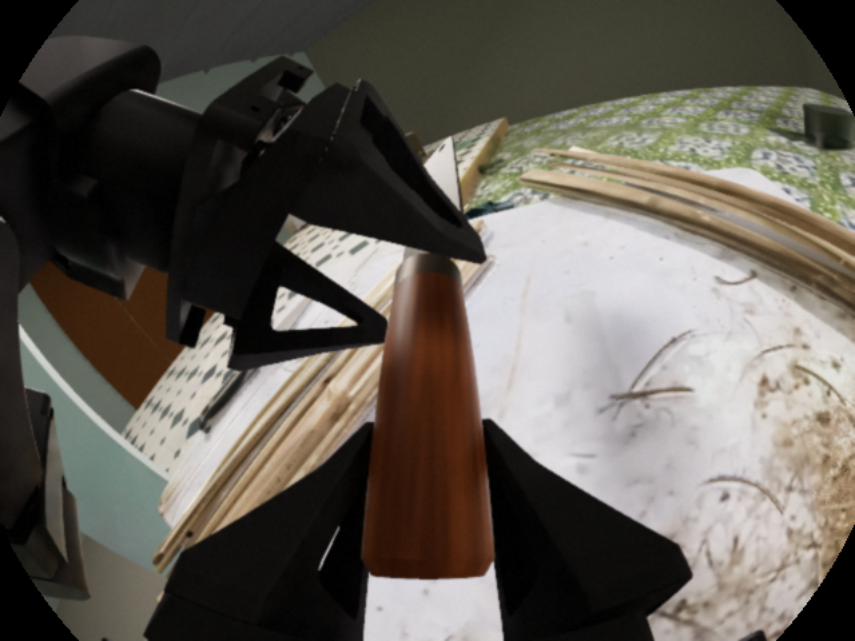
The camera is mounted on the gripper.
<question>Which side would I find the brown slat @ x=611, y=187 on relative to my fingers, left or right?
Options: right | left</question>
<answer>right</answer>
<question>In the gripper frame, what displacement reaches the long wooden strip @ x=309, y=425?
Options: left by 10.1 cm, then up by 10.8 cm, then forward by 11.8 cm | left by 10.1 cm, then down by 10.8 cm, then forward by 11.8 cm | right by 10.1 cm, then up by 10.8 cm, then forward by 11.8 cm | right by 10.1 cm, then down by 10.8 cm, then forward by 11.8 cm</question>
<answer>left by 10.1 cm, then down by 10.8 cm, then forward by 11.8 cm</answer>
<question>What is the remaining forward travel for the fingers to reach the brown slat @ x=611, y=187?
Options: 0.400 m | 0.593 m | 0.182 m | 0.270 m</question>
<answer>0.270 m</answer>
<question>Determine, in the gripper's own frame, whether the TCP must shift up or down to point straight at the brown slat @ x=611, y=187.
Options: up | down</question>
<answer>up</answer>
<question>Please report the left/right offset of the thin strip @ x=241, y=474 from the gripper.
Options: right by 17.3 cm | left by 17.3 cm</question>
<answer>left by 17.3 cm</answer>
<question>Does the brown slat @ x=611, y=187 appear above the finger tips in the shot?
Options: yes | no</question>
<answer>yes</answer>
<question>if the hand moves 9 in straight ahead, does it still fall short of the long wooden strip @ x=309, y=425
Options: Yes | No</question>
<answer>No</answer>
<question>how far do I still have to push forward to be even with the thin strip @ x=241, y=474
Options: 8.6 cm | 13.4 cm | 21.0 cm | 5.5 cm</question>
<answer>8.6 cm</answer>
